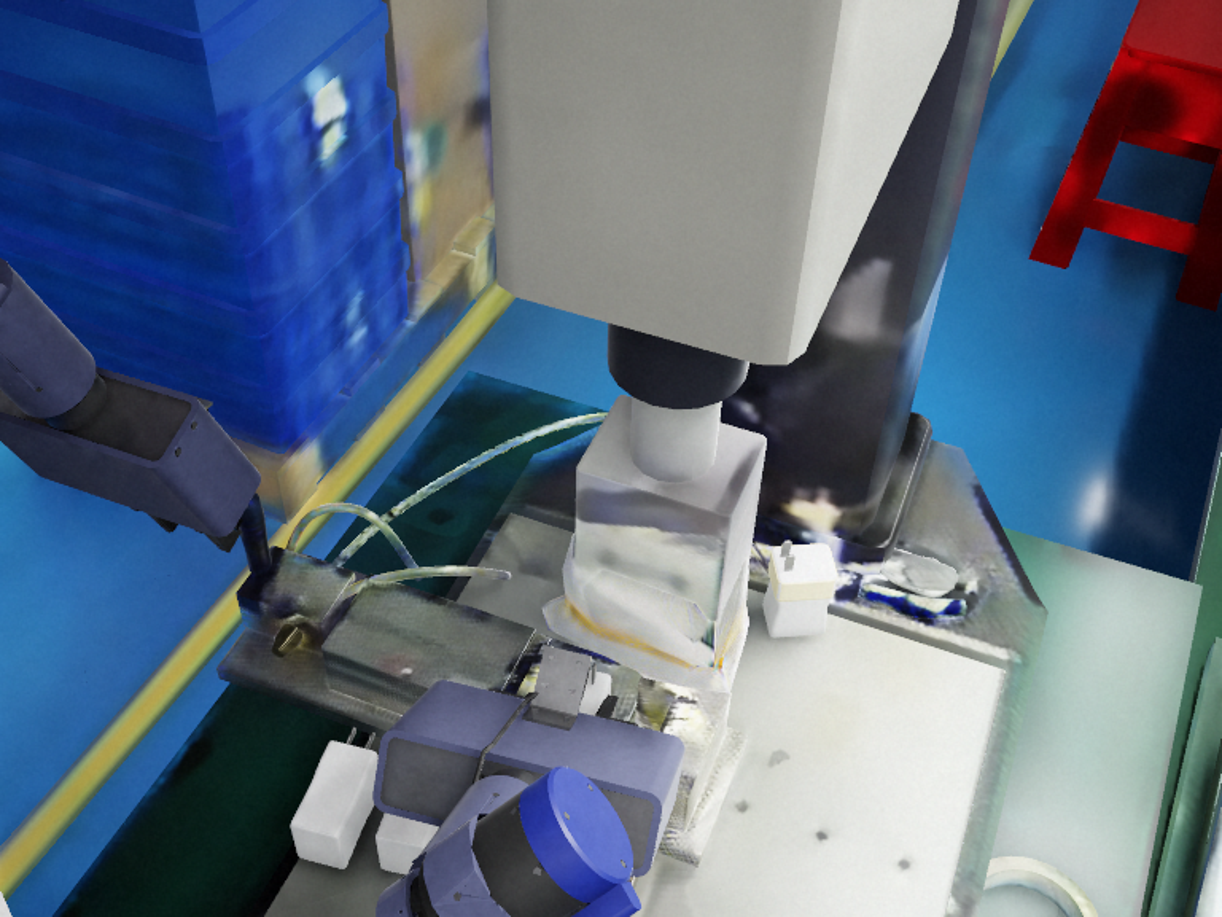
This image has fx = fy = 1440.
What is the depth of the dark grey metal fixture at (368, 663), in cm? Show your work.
Real size ≈ 10.0 cm
Endpoints: (348, 725), (396, 582)
Size in pixels = sqrt((396 - 348)^2 + (725 - 582)^2) = 151 px
Distance from the camera = focal length * real size / size in pixels = 1440 * 10.0 / 151 = 95.4 cm
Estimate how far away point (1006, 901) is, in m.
0.990
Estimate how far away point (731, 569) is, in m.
0.753
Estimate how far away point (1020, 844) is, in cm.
102.1
